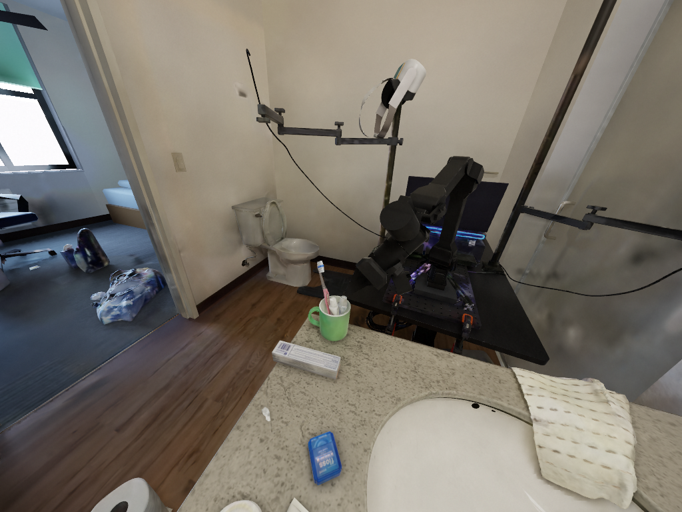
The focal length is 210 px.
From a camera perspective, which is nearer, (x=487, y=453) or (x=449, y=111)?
(x=487, y=453)

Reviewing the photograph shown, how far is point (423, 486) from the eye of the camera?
384 millimetres

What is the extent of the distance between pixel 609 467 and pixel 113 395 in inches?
75.22

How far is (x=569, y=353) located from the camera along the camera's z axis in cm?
98.3

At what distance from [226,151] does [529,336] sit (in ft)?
6.928

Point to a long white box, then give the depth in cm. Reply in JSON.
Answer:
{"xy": [322, 361], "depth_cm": 43.2}

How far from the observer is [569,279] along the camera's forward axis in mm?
1063

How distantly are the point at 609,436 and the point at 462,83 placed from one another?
2.053m

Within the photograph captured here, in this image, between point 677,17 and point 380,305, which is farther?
point 677,17

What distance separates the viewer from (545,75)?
53.15 inches

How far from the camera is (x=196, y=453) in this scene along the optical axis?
3.149 ft

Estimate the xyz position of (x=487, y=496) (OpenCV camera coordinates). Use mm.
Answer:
(264, 433, 379)

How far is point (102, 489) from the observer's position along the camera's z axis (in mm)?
846

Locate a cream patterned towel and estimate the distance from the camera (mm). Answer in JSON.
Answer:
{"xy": [565, 415], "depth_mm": 374}

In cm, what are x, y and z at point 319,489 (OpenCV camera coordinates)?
(-3.0, 32.3, 29.0)

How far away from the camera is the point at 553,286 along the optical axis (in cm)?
115.4

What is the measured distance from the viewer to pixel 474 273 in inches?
37.57

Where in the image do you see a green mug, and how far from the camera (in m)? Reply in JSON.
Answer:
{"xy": [334, 330], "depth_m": 0.494}

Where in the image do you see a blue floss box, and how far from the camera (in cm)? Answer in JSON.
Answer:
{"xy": [322, 469], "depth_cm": 29.6}

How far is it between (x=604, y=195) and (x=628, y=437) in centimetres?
112.4

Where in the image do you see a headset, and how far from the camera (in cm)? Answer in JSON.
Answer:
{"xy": [411, 77], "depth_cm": 70.9}

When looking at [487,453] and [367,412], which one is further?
[487,453]
